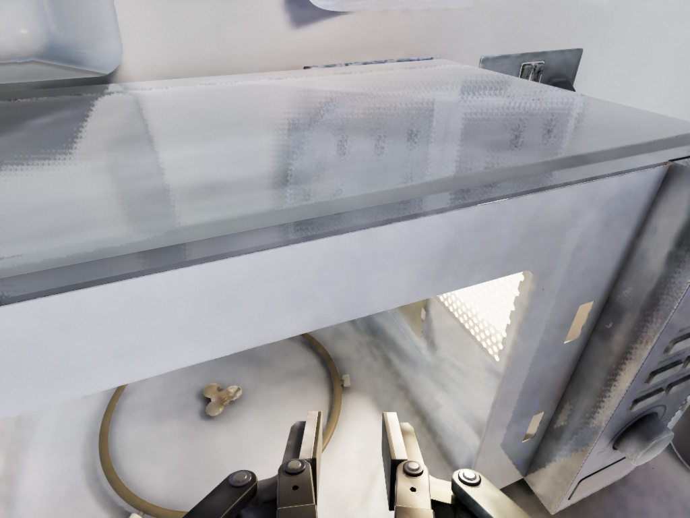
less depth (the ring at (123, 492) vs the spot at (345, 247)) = The spot at (345, 247)
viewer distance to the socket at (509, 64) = 44.5 centimeters
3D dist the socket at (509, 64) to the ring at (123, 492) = 51.7 centimeters
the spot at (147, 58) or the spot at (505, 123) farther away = The spot at (147, 58)
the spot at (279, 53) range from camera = 35.2 centimeters
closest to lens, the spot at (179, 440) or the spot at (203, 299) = The spot at (203, 299)
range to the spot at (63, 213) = 12.2 centimeters
